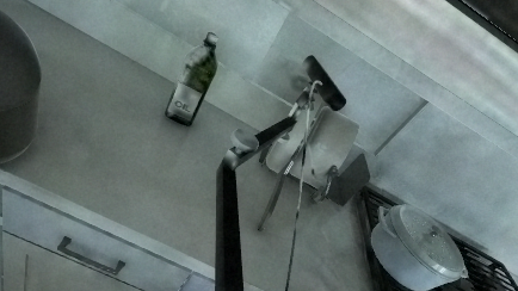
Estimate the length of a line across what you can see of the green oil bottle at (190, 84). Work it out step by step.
Real size ~ 25.5 cm
Edge pixels: (174, 121), (209, 45)
Apparent size = sqrt((209 - 174)**2 + (121 - 45)**2) = 84 px
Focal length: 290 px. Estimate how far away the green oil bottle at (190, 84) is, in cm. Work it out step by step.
Distance = focal length * real size / apparent size = 290 * 25.5 / 84 = 88.0 cm
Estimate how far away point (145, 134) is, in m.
0.81
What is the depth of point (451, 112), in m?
0.44
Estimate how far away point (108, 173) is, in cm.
66.2
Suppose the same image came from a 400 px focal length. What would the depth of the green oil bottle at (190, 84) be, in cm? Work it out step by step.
Distance = focal length * real size / apparent size = 400 * 25.5 / 84 = 121.4 cm
